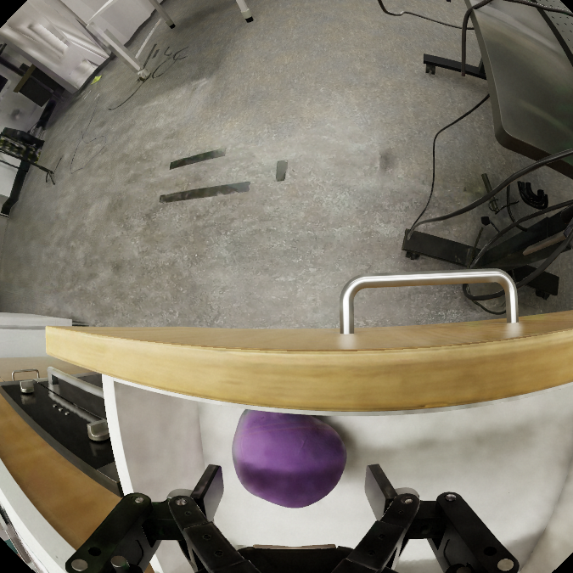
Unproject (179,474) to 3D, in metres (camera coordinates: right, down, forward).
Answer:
(-0.090, 0.156, 0.172)

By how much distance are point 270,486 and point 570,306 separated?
4.002 ft

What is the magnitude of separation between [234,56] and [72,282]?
5.838 ft

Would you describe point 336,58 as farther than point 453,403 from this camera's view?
Yes

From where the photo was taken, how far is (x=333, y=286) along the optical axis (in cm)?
90.5

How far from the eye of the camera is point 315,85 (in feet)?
3.36

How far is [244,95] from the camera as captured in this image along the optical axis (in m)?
1.13

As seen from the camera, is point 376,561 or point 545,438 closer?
point 376,561

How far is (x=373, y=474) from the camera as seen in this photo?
111 mm

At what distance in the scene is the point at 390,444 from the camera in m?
0.17

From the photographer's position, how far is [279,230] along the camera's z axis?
983 mm

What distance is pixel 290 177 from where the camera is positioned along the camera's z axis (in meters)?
1.00

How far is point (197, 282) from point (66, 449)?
852 millimetres

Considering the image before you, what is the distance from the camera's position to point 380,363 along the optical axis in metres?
0.07

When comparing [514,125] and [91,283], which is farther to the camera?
[91,283]

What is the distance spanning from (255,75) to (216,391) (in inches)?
62.66

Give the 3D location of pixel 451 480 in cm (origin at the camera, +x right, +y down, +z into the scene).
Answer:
(13.3, 15.9, 14.8)

